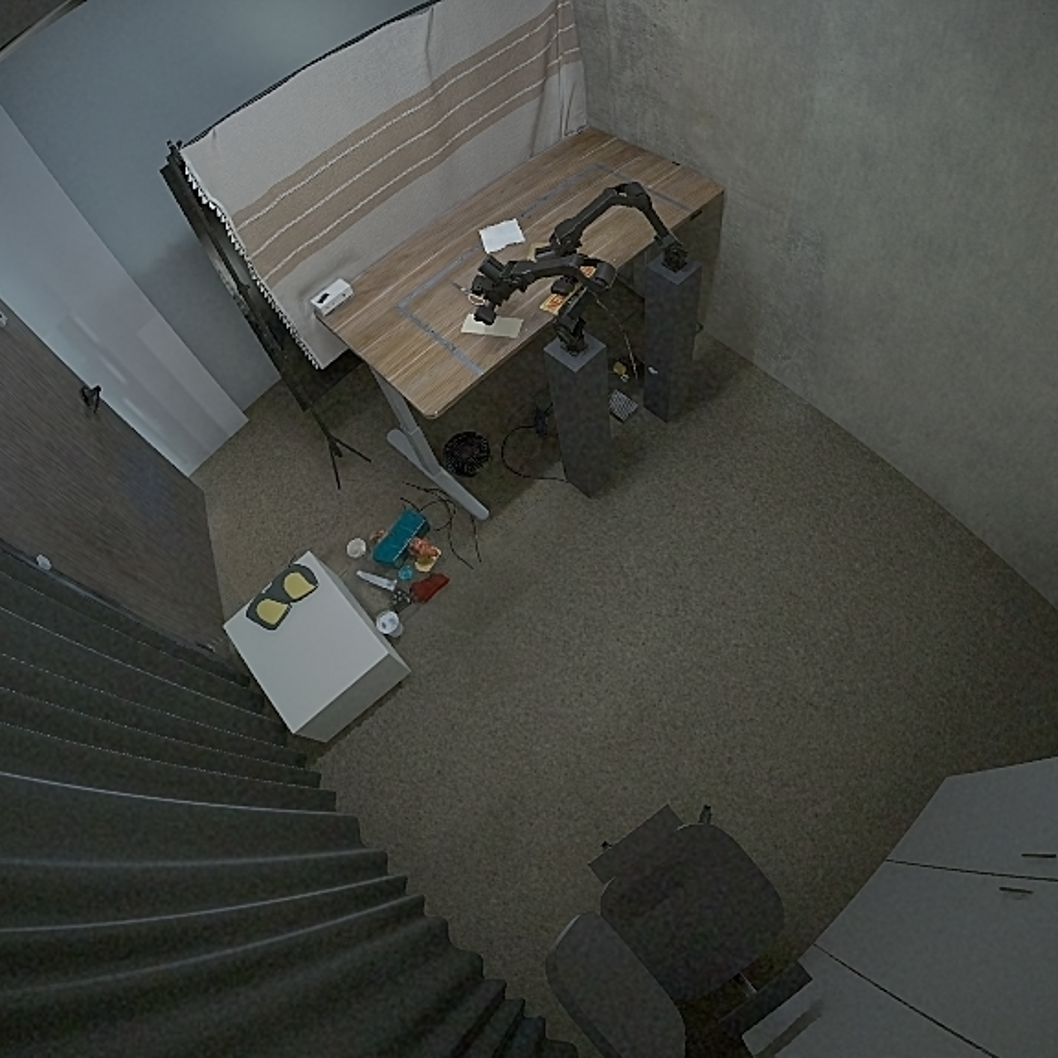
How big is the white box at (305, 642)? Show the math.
Physical size ≈ 62.1 cm
Edge pixels: (264, 588), (361, 714)
Size in the image = √((361 - 264)² + (714 - 588)²) = 159 px
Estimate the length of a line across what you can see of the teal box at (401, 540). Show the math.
Physical size ≈ 27.3 cm
Edge pixels: (380, 566), (422, 515)
Size in the image = √((422 - 380)² + (566 - 515)²) = 66 px
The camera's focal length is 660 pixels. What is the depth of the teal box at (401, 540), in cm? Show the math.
Depth = focal length × physical size / size in the image = 660 × 27.3 / 66 = 273.0 cm
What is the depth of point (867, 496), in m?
2.538
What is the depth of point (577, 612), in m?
2.531
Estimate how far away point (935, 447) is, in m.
2.282
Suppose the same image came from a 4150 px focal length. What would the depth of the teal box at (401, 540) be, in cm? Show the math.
Depth = focal length × physical size / size in the image = 4150 × 27.3 / 66 = 1716.6 cm
